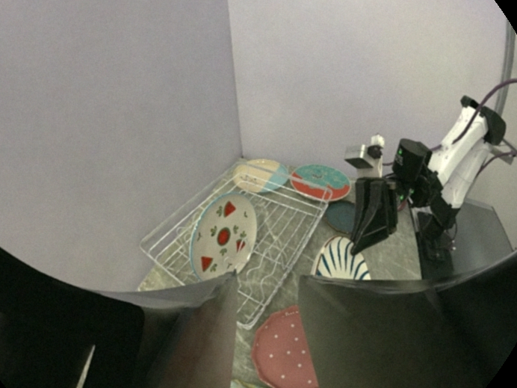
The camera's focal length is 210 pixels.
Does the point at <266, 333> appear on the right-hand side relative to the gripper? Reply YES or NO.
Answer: YES
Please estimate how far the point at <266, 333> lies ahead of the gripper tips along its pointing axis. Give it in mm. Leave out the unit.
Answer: 154
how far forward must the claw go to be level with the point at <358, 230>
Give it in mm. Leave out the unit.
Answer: 193
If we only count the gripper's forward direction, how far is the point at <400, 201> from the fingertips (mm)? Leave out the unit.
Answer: 214
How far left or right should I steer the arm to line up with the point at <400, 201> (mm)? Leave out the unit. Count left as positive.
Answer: -267
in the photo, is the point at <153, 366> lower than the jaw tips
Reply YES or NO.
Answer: YES
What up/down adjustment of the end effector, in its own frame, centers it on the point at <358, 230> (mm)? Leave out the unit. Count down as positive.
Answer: 122
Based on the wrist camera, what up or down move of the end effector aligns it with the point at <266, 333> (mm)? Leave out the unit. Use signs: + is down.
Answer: 350
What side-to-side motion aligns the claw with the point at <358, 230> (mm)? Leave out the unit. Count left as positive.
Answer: -172
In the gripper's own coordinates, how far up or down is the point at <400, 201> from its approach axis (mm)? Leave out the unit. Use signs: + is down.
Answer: 83
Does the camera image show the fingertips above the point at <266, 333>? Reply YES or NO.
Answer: YES
